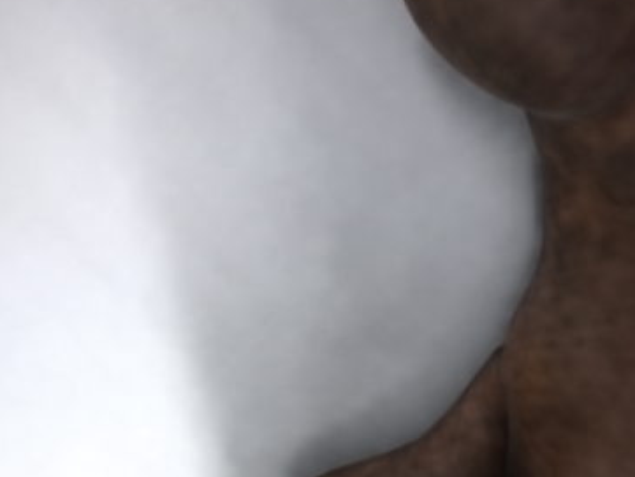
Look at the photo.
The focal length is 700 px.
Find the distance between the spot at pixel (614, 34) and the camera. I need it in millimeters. 91 millimeters.
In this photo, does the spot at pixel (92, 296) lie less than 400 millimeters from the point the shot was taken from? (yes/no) Yes.
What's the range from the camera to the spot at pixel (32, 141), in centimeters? 16.4 centimeters.
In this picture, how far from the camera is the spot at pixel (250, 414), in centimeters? 19.3 centimeters.
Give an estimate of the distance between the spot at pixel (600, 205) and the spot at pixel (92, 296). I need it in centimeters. 12.1 centimeters.
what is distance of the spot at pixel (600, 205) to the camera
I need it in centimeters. 13.0 centimeters.
